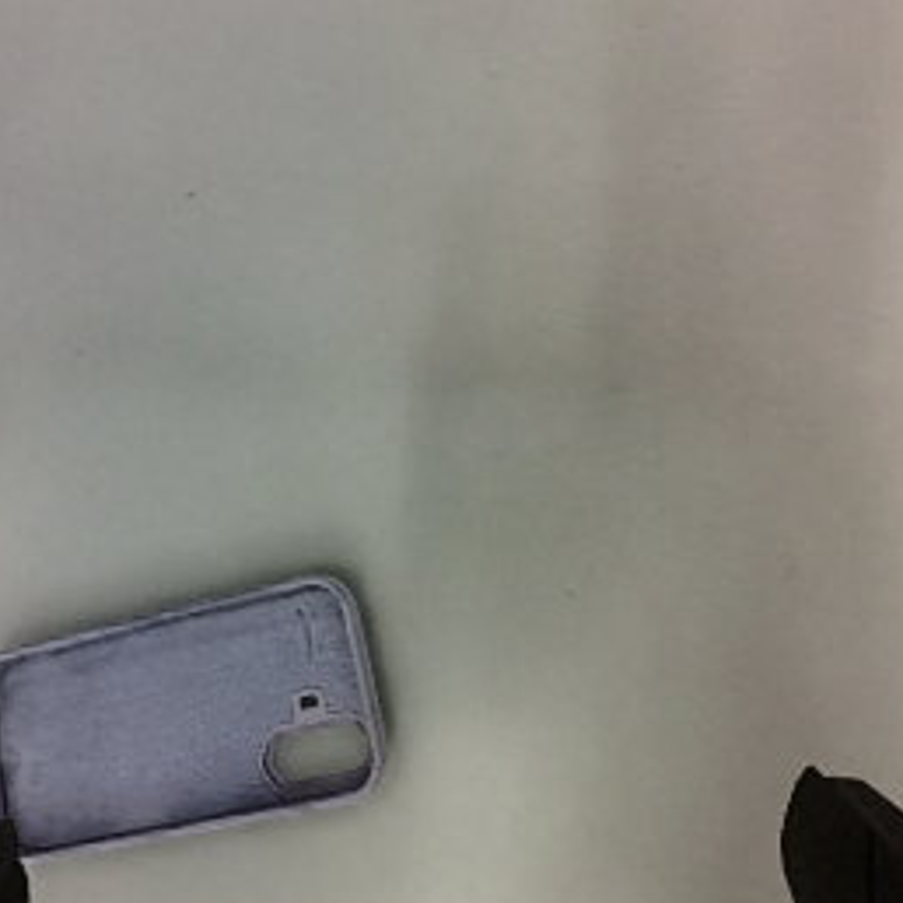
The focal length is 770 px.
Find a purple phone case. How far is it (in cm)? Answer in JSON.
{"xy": [141, 743], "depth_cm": 28.2}
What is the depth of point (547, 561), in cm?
26.4
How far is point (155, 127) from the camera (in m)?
0.323
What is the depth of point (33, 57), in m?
0.343
